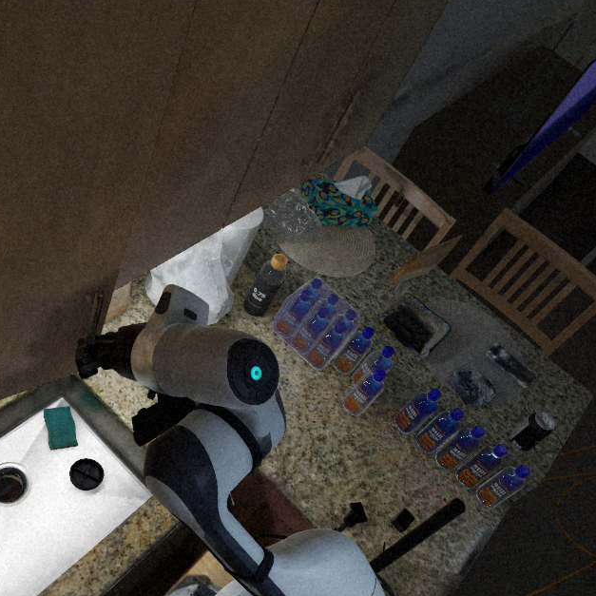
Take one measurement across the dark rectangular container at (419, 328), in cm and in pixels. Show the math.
Real size ≈ 17.1 cm
Edge pixels: (391, 304), (438, 345)
Apparent size = √((438 − 391)² + (345 − 304)²) = 62 px
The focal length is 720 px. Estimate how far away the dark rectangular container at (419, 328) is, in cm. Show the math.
Depth = focal length × real size ÷ apparent size = 720 × 17.1 ÷ 62 = 198.6 cm
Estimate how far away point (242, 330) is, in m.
2.06
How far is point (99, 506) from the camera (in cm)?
177.8
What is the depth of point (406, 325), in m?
2.02
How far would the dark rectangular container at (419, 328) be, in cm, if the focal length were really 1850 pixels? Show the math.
Depth = focal length × real size ÷ apparent size = 1850 × 17.1 ÷ 62 = 510.2 cm
